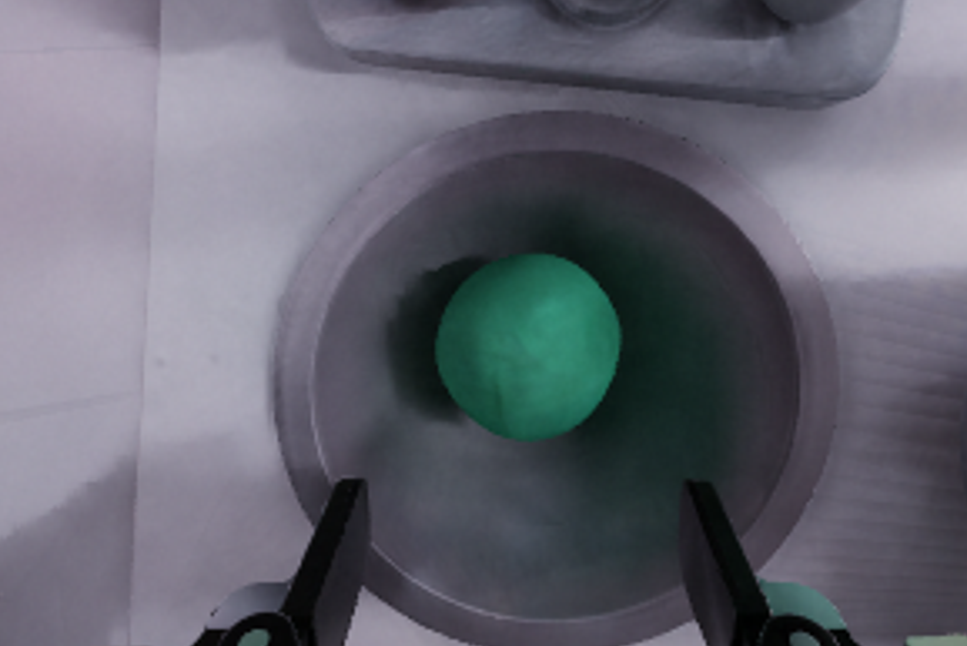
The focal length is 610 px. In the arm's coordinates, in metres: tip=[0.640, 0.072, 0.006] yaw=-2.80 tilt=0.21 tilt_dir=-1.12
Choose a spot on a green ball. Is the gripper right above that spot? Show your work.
Green ball: at (550, 333)
Spot straight below the gripper: (525, 426)
Gap right in the image: about 0.008 m
Gap up in the image: about 0.031 m
Image right, in the arm's axes = (cos(yaw), sin(yaw)) = (cos(-2.80), sin(-2.80)) = (-0.942, -0.335)
Image up, in the arm's axes = (-sin(yaw), cos(yaw)) = (0.335, -0.942)
Move = gap right * image right + gap up * image up = 0.008 * (-0.942, -0.335) + 0.031 * (0.335, -0.942) = (0.003, -0.032) m
Target = tip + move = (0.640, 0.072) + (0.003, -0.032) = (0.643, 0.040) m
Length of the move = sqrt(0.003^2 + (-0.032)^2) = 0.032 m
Lined up (within 0.02 m)? 0.032 >= 0.02, so no
